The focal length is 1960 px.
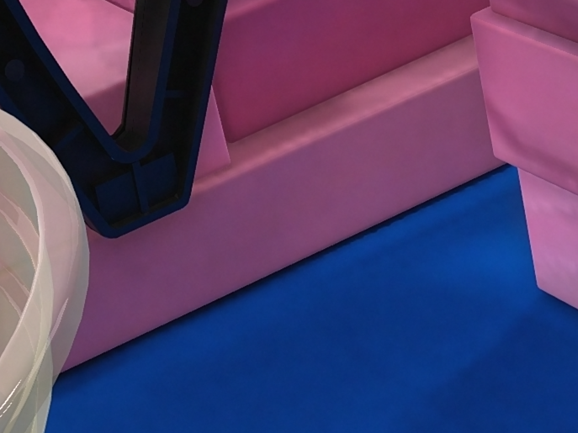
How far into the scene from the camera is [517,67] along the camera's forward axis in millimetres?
242

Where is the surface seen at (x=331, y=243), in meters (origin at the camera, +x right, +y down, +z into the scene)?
(0.006, 0.004, 0.287)

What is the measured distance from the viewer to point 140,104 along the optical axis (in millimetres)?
253

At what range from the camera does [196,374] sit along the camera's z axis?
0.27 metres

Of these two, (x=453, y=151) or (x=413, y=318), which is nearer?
(x=413, y=318)

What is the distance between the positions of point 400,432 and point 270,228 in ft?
0.16

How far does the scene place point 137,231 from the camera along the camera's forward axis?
0.27 metres

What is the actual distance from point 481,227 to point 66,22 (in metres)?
0.07

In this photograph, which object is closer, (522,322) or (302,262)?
(522,322)

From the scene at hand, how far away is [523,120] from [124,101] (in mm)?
52

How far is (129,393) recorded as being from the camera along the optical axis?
265mm

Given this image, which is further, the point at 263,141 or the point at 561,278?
the point at 263,141

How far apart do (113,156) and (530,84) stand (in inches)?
2.12

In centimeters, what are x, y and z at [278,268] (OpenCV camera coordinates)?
(-0.2, 0.8, 28.4)

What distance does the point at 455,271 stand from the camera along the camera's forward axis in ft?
0.90

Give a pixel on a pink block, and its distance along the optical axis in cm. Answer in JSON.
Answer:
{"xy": [543, 96], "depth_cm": 24.0}

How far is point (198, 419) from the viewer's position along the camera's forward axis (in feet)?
0.84

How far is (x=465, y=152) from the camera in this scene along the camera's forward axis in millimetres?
294
